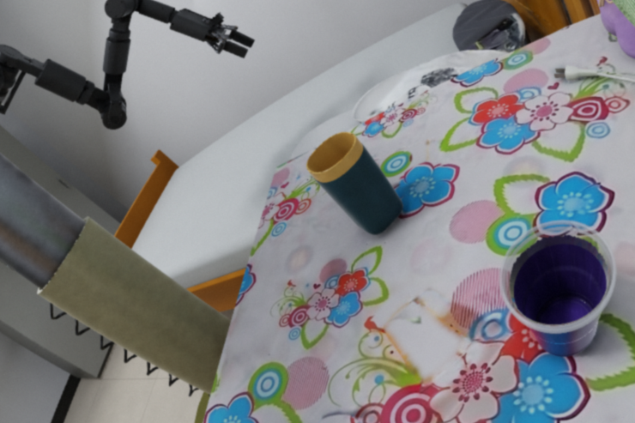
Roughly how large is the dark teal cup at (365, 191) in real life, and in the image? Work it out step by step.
Real span ≈ 11.9 cm
Edges: (322, 143), (393, 222)
Span in the image = sqrt((393 - 322)^2 + (222 - 143)^2) = 106 px
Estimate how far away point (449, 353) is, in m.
0.291
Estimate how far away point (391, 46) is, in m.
1.252
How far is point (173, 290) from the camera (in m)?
0.647
